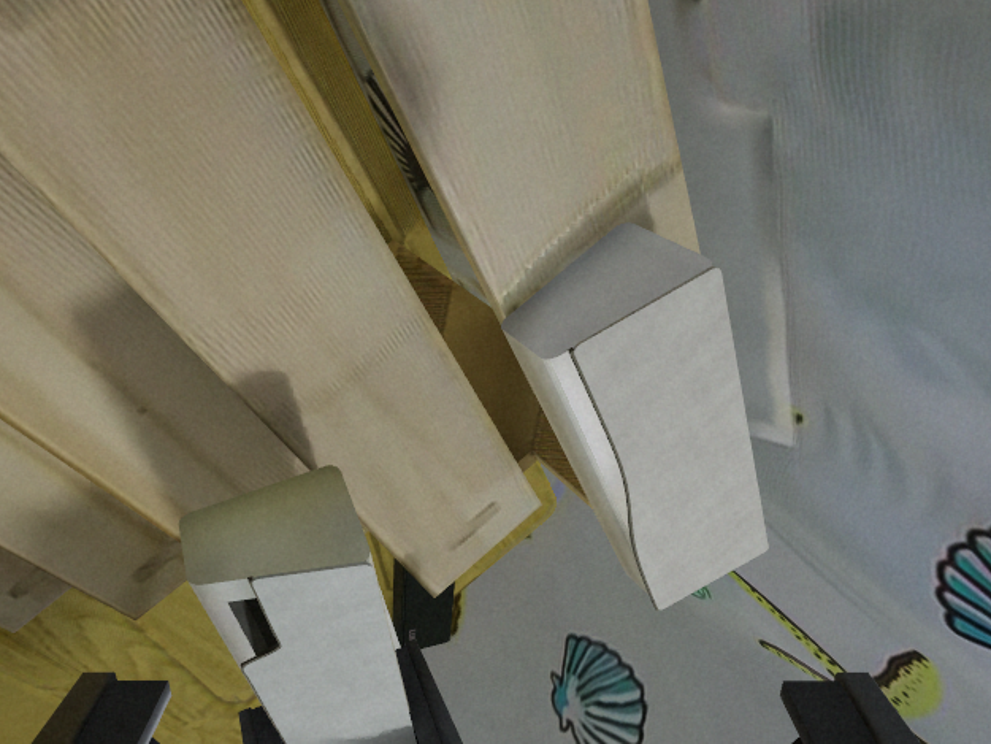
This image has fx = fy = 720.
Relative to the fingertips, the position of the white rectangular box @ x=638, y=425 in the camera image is higher.
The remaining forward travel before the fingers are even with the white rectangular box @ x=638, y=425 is 0.096 m.
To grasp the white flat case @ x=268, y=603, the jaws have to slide left.
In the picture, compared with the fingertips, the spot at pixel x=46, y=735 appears lower.
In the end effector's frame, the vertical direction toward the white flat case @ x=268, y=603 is down.
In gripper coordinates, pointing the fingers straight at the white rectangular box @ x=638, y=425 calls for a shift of 0.048 m to the right and 0.011 m down.
